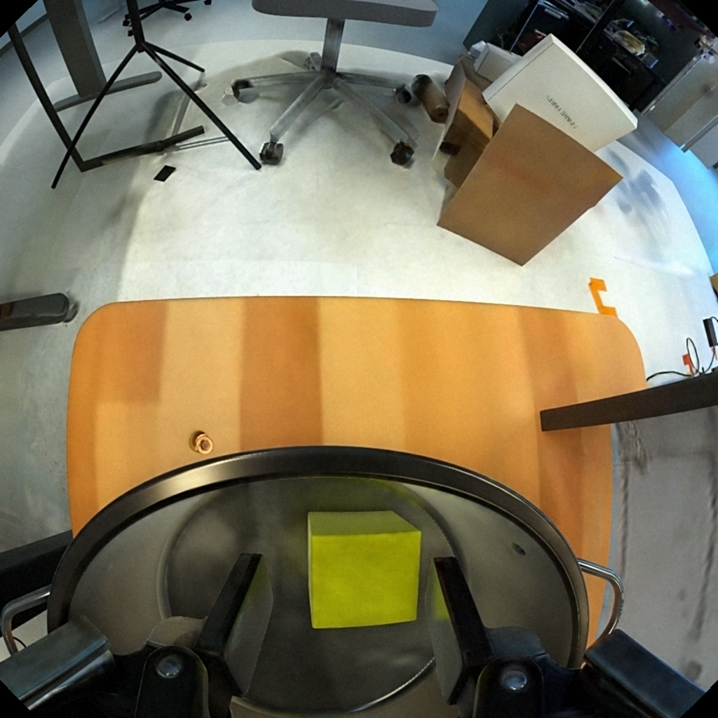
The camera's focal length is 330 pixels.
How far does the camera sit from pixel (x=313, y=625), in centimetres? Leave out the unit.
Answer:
6.8
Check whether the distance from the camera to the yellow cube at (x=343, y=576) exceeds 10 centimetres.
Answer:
No
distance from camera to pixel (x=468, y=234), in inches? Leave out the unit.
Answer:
33.2
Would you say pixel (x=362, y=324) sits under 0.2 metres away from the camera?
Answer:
Yes
